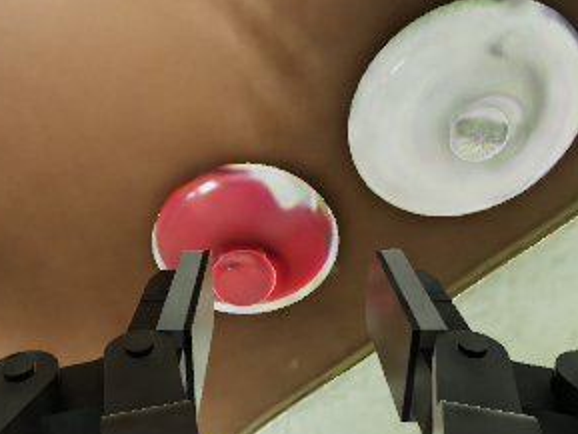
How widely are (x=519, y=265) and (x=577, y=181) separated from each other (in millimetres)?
50

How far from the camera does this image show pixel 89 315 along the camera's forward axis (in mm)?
262

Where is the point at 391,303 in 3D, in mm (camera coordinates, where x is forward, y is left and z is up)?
(118, -21, -18)

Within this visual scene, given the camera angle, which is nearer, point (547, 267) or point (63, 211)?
point (63, 211)

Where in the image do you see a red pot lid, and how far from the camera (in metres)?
[249, 217], 0.216 metres

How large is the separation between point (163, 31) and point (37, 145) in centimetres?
6.9

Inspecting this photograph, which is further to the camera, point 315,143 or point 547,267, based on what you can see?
point 547,267

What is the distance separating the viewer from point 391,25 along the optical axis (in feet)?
0.63

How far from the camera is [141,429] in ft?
0.23

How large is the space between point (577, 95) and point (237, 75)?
12.1 centimetres

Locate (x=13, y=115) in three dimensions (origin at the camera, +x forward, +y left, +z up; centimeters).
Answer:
(19.9, 10.4, 3.8)

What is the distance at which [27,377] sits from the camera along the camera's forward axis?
84 millimetres

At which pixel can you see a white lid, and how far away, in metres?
(529,71), 0.193 metres

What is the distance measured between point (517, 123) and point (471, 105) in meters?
0.02

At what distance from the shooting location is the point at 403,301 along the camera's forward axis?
0.11 meters

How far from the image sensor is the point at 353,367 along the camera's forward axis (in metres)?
0.30

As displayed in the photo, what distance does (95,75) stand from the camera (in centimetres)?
19.3

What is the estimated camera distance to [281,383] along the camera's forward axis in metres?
0.30
